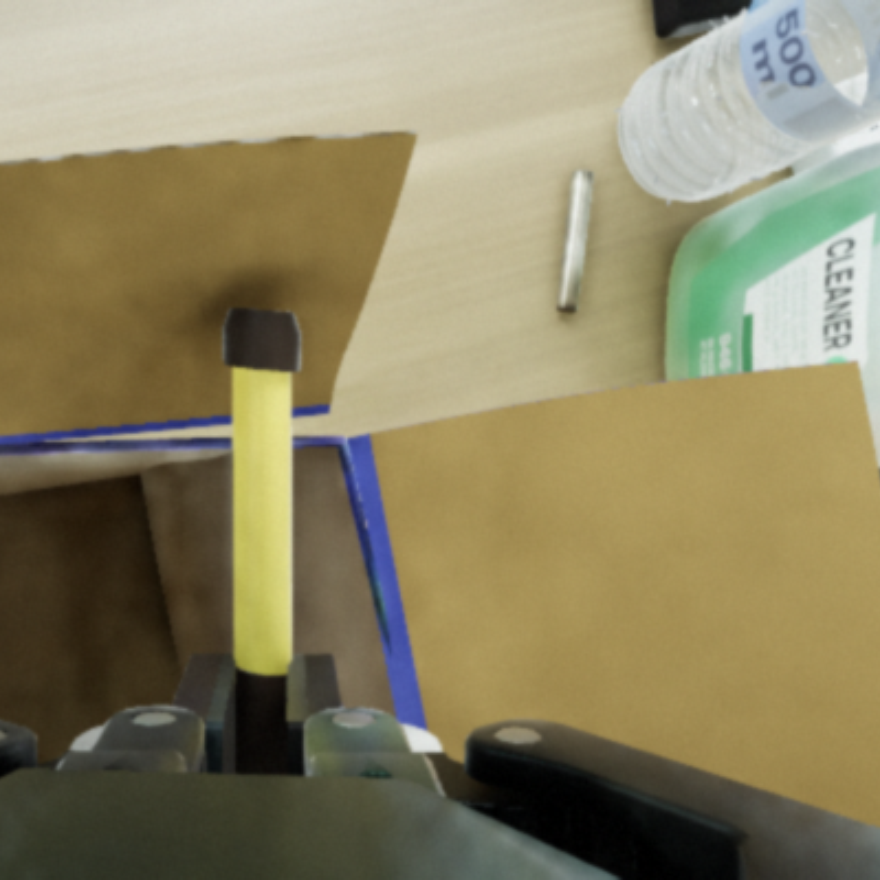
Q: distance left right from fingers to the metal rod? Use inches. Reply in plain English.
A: 5.0 inches to the right, roughly.
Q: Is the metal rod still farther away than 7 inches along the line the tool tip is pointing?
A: yes
